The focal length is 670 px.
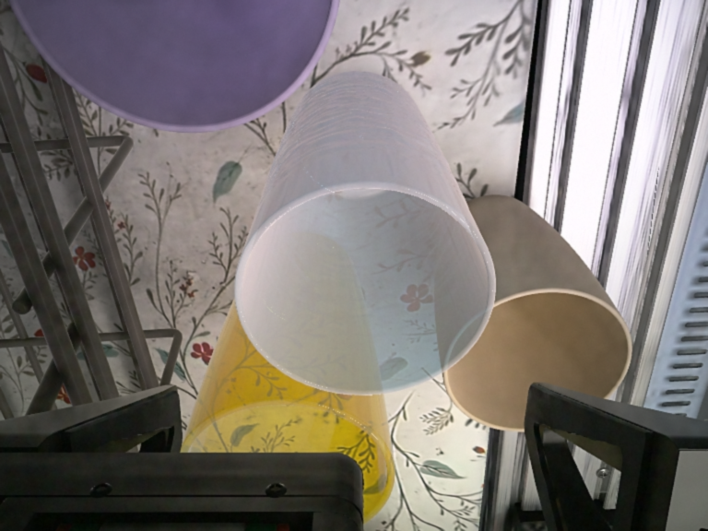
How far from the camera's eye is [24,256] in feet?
0.59

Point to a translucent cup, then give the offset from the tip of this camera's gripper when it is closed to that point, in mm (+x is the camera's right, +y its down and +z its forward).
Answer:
[363, 186], offset (3, -61, 13)

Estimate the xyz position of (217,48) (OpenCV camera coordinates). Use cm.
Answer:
(-4.9, -7.8, 24.1)

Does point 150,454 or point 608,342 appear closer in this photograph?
point 150,454

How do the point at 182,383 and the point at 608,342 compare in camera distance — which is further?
the point at 182,383

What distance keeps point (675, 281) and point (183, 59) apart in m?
0.30

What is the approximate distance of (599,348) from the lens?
0.984ft

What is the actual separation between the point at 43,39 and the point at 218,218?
17.8cm

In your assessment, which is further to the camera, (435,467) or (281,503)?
(435,467)

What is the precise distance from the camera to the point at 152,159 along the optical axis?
337 millimetres

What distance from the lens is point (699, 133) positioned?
333 mm

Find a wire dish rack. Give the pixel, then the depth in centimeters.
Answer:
(18, 128), 18.3 centimeters

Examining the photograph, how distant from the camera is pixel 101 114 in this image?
32.4 centimetres

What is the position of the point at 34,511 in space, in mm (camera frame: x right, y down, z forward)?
(-42, 32, 88)

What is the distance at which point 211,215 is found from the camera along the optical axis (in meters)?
0.35

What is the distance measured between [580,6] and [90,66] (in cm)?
22.2

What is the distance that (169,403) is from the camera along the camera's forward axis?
16.4 centimetres

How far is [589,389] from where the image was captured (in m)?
0.30

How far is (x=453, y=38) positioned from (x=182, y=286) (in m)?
0.20
